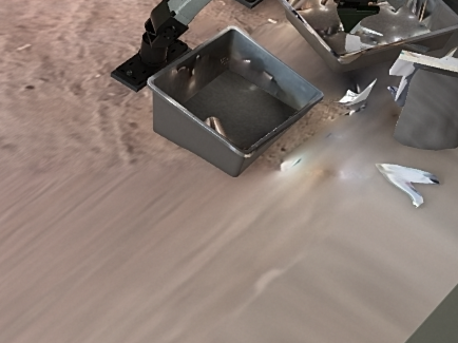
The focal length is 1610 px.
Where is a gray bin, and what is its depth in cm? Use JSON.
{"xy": [244, 67], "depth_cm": 384.3}
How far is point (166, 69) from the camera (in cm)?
361.7
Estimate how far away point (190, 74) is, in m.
3.714
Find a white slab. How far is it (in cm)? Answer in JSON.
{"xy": [452, 65], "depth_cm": 371.9}
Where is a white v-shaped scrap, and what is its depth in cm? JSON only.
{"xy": [404, 175], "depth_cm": 369.3}
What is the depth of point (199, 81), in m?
3.769
